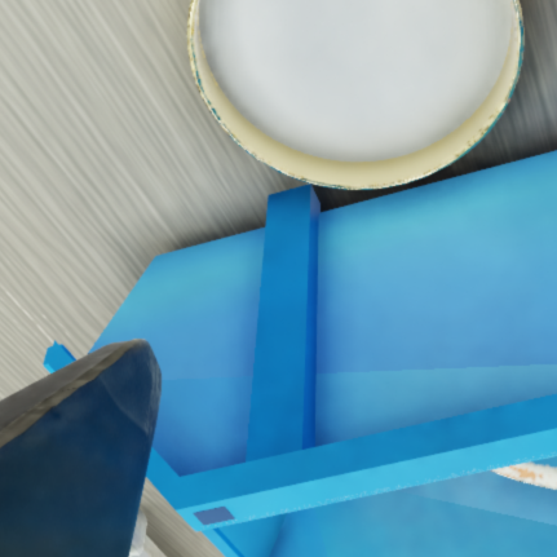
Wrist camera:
Depth of the spot at (381, 295) from the viewer? (Unit: inches)
9.5 inches
How far into the scene is the spot at (401, 393), counting from the camera? (Unit: inches)
8.5 inches
Estimate depth: the spot at (459, 116). (Unit: inches)
10.1 inches
Please verify whether the lens is less than 5 inches from the spot at (463, 238).
No
